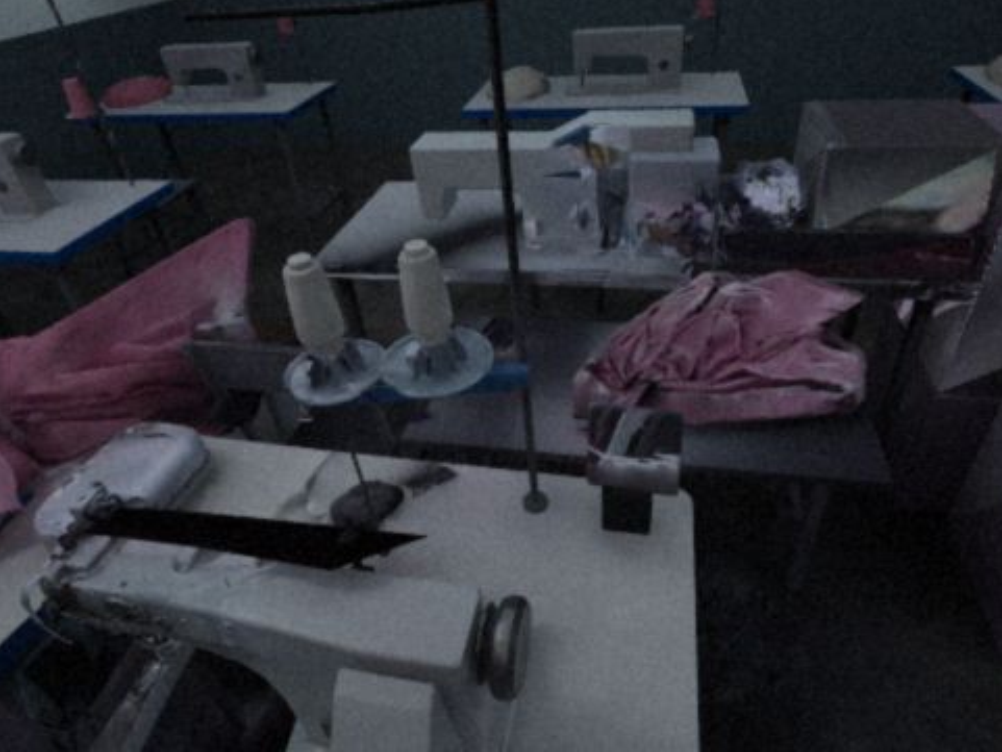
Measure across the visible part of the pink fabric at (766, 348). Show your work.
Physical span ≈ 53.5 cm
Edges: (597, 348), (859, 348)
Span in pixels = 859 - 597 = 262 px
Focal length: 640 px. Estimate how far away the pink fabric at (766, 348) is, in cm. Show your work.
Depth = focal length * physical span / span in pixels = 640 * 53.5 / 262 = 130.7 cm
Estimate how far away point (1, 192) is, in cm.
204.8
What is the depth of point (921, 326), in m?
1.50
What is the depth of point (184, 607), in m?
0.59
